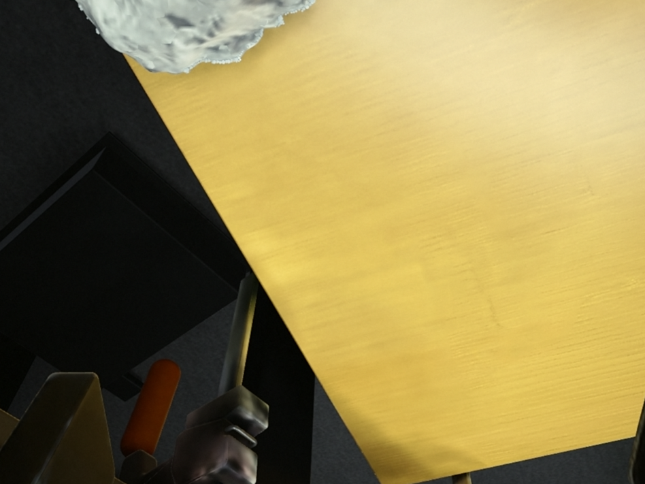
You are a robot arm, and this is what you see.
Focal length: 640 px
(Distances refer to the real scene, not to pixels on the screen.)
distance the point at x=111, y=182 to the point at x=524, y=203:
0.858 m
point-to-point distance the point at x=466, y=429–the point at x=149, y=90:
0.344 m
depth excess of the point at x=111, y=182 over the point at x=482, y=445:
0.577 m
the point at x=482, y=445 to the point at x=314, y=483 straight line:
1.384 m
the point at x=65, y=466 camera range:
0.088 m
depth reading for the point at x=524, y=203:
0.380 m
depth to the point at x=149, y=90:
0.346 m
